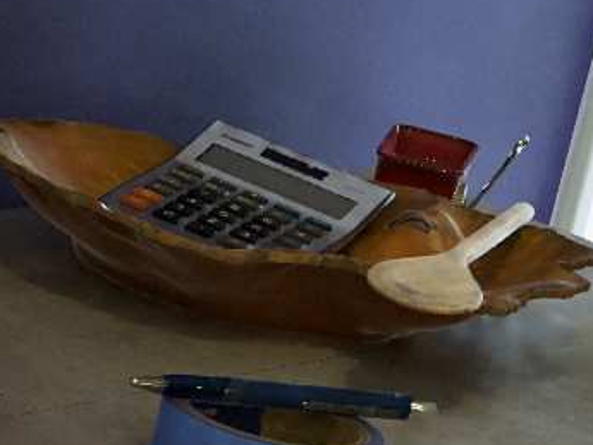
[request] Does the camera see point <134, 191> from a shorter distance than the blue pen at pixel <270, 399>? Write 1 for yes and 0 for no.
[reply] 0
[request] What's the z-distance of point <260, 243> from the camera?
[reply] 2.11 meters
[request] Can you tell how far point <236, 299> is from the camera?
[reply] 2.06 meters
[request] Depth estimate for the wooden spoon at pixel <406, 284>, please.
[reply] 1.99 meters
[request] Work out how far point <373, 162> is from the camera's viewpoint.
[reply] 2.59 meters
